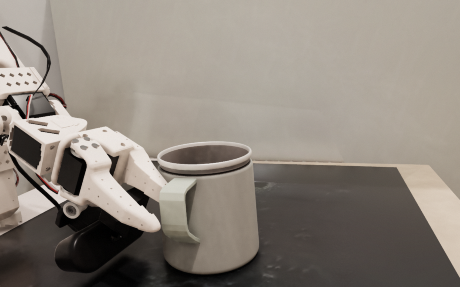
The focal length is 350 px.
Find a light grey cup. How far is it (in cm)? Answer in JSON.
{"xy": [201, 226], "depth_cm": 29.2}
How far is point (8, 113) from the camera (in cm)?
29.1
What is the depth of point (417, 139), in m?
0.57
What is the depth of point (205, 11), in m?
0.61
